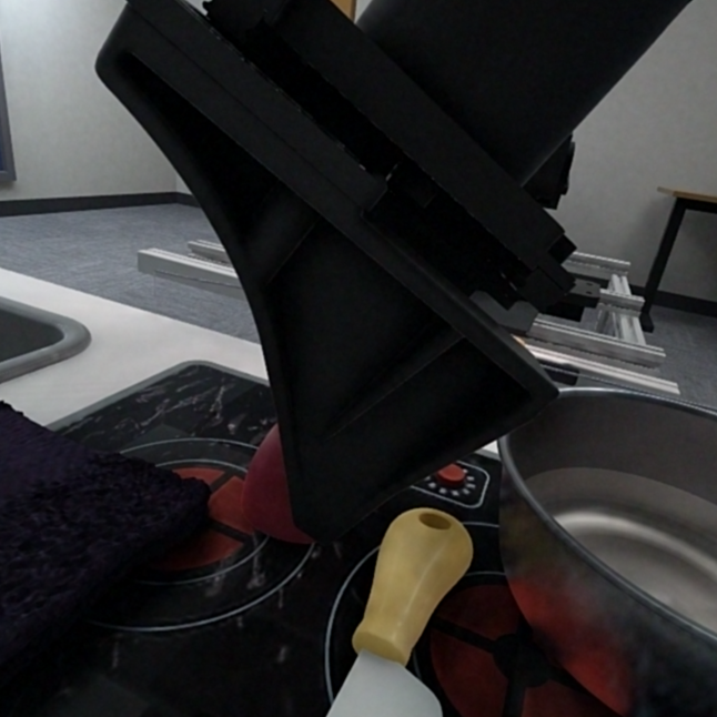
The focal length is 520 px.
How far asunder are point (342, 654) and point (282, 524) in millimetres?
45

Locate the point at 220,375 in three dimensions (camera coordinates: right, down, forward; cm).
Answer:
(-7.2, 0.9, 27.4)

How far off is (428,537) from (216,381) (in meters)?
0.15

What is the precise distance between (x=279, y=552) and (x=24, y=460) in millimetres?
86

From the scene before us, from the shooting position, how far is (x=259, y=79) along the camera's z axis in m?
0.08

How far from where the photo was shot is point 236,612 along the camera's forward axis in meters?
0.14

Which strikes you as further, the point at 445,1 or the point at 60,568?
the point at 60,568

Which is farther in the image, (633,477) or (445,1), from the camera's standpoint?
(633,477)

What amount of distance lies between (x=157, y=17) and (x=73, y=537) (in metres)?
0.13

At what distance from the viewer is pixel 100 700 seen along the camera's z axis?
11.9 cm

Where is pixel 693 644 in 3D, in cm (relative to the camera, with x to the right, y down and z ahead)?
(6.5, 5.5, 9.9)

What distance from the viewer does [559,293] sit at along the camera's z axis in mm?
111

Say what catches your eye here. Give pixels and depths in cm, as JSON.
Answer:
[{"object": "knife", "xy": [409, 577], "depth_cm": 14.3}]

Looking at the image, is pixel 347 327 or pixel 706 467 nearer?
pixel 347 327

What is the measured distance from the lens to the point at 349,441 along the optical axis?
12.8 centimetres

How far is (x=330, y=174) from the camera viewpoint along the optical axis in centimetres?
8.7

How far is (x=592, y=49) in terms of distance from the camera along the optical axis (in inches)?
4.10

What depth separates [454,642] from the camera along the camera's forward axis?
0.14 metres
